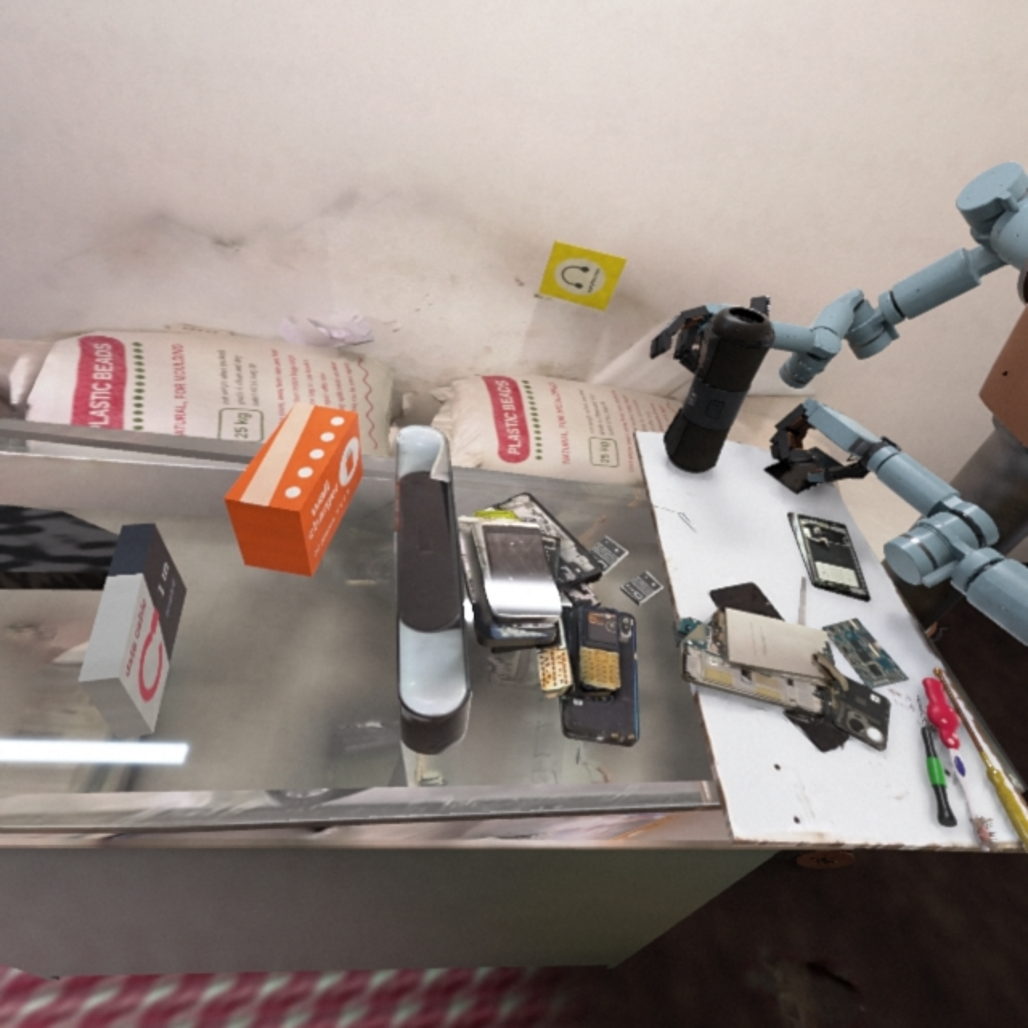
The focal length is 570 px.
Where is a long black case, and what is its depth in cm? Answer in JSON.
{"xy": [421, 542], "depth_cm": 66.8}
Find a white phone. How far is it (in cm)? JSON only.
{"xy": [513, 595], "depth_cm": 65.0}
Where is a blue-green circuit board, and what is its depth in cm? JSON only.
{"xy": [885, 670], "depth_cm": 69.5}
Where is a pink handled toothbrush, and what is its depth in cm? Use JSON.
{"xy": [935, 705], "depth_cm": 64.9}
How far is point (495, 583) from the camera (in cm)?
65.9
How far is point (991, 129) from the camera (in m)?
1.431
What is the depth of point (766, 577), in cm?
78.8
